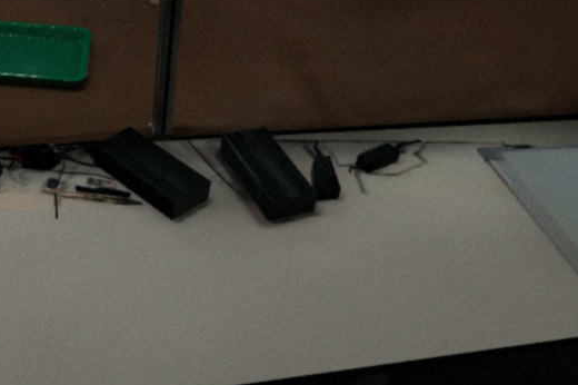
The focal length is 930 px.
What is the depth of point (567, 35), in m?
2.78
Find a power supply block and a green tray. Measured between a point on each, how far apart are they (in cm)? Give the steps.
Power supply block: pixel (167, 177), depth ≈ 200.4 cm
Green tray: pixel (23, 51), depth ≈ 243.6 cm
Gap in the image plane ≈ 49.5 cm
Depth gap = 243.6 - 200.4 = 43.2 cm
Distance = √(gap in the image plane² + depth gap²) = √(49.5² + 43.2²) = 65.7 cm
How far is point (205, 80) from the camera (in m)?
2.41
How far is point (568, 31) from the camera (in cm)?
279.3
